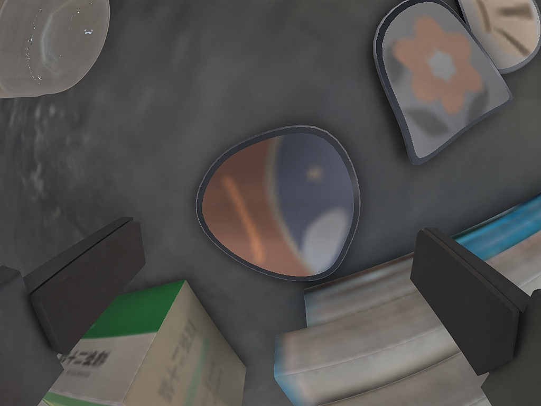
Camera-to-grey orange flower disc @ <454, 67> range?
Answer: Depth: 87 mm.
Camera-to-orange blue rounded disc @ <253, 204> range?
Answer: Depth: 114 mm.
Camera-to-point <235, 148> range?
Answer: Depth: 109 mm.
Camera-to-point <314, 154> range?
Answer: Depth: 106 mm.
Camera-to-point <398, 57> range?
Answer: Depth: 89 mm.
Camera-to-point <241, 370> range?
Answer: Depth: 149 mm.
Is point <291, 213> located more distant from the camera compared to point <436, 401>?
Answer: Yes.
